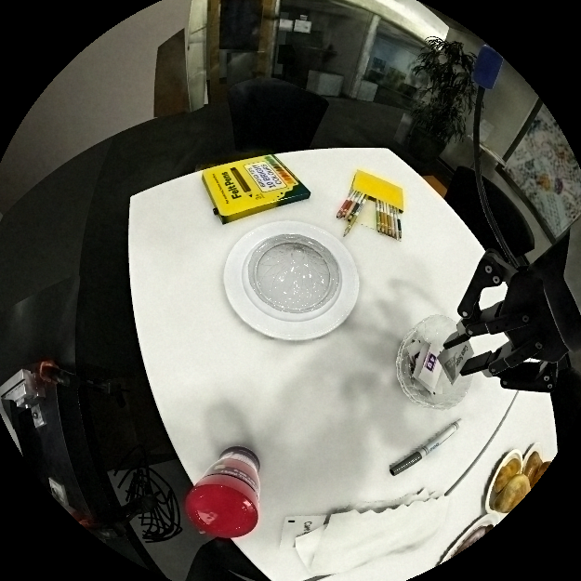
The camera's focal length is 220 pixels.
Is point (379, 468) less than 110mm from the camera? No.
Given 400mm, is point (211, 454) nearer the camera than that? Yes.
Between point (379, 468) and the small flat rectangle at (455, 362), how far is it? 167mm.
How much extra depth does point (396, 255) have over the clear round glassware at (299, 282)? 80mm.
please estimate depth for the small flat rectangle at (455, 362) 169mm.
